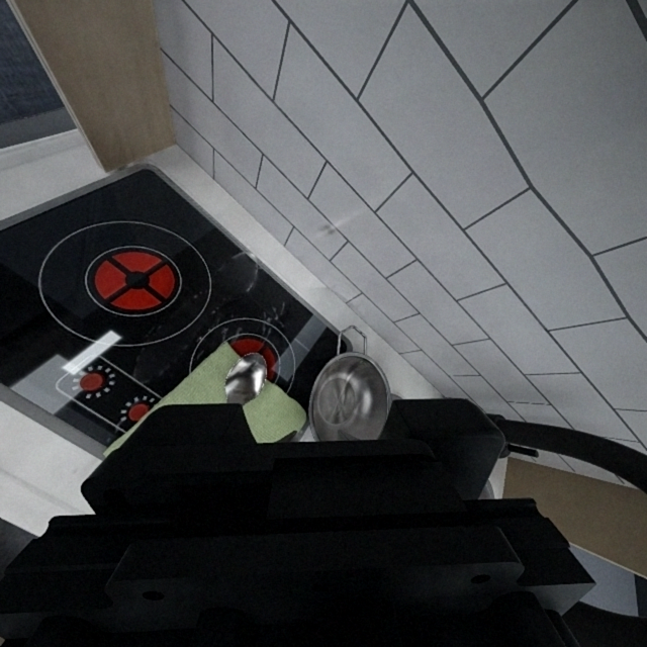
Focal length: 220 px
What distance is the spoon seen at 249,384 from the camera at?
191 mm
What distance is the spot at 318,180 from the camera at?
168 mm
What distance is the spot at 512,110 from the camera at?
96 mm
